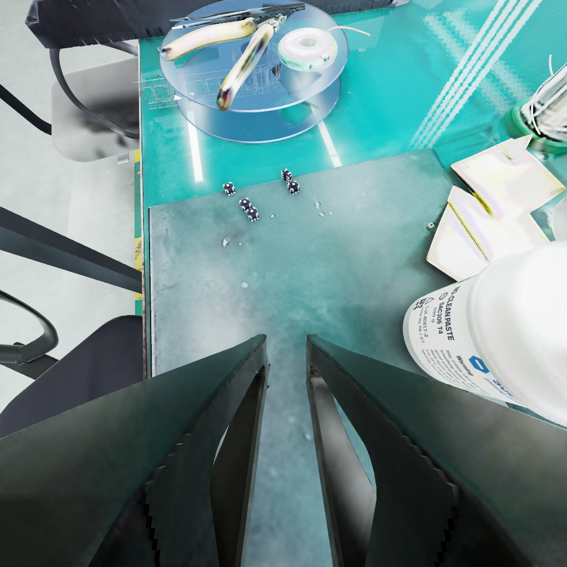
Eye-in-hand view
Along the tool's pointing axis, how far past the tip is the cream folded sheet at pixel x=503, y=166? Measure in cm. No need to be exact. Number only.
11

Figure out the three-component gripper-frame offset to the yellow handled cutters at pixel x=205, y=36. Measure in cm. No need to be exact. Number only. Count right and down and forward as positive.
[-7, -22, 14]

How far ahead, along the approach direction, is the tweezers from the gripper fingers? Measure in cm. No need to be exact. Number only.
17

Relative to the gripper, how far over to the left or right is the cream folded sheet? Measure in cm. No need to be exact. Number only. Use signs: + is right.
19

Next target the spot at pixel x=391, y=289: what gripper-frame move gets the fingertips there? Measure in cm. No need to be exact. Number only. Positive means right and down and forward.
[8, -1, 6]

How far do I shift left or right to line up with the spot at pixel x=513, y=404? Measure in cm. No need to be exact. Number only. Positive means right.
14

